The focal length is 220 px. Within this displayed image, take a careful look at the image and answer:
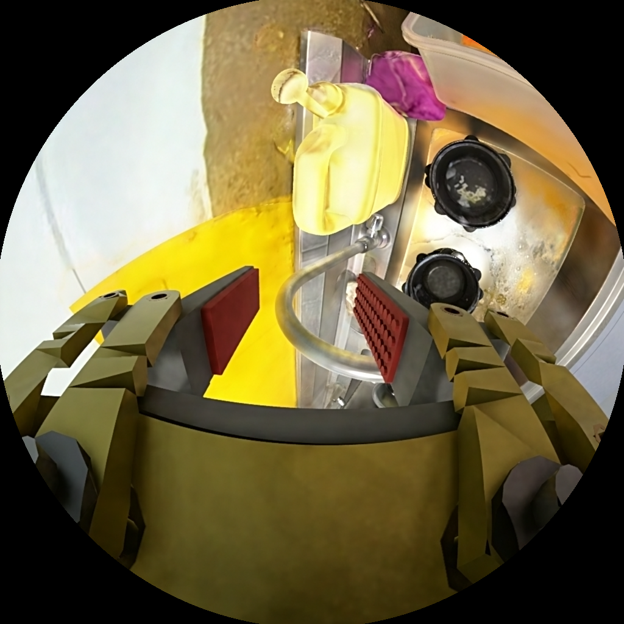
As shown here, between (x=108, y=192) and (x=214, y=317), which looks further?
(x=108, y=192)

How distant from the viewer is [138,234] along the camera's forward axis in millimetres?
133

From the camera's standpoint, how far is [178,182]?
0.14 m

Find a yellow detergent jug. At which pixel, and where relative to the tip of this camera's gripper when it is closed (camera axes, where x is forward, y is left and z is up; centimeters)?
(341, 176), offset (6.0, -2.9, 11.0)

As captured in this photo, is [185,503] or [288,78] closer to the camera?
[185,503]

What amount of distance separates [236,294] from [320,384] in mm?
693

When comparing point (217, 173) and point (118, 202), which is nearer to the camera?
point (118, 202)

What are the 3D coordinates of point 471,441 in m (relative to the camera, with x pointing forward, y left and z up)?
(0.014, -0.015, -0.012)

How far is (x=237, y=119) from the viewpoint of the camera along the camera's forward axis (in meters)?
0.15

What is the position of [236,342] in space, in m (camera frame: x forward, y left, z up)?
(0.073, 0.027, -0.011)

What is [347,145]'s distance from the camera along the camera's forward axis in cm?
14.7

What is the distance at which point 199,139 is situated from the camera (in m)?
0.13

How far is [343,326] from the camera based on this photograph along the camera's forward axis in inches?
21.74

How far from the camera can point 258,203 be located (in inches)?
9.06

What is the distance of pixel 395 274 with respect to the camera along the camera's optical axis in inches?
20.31

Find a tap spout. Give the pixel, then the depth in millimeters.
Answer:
(341, 364), 133 millimeters

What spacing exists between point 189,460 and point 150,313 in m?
0.03

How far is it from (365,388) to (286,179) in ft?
3.21

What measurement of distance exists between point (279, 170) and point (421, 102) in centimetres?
23.5
